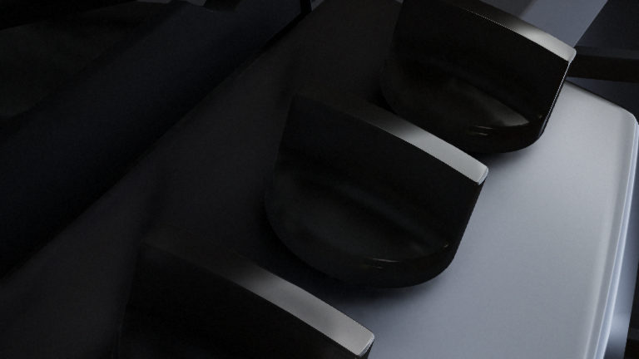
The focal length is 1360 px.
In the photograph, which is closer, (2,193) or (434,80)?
(2,193)

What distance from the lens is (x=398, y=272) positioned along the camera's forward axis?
32.4cm

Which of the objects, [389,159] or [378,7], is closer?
[389,159]

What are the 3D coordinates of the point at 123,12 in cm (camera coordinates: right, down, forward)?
(-7.2, -6.2, 49.9)

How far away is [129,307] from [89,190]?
0.280 feet

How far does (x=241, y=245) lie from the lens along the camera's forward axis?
33.2 centimetres

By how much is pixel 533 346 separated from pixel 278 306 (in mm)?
86

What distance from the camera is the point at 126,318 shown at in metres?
0.28

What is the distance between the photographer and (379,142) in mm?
324

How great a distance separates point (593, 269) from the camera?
35.6 centimetres

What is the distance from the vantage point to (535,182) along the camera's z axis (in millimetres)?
380

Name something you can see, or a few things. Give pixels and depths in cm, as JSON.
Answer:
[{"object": "stove knob", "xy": [349, 195], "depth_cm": 33.1}]

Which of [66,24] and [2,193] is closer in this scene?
[2,193]

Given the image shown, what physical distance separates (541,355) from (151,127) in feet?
0.43

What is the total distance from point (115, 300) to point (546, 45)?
142 mm

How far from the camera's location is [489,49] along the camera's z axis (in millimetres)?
379

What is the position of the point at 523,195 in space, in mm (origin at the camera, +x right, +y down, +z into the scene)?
(56, 4, 374)

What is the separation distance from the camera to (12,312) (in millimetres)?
299
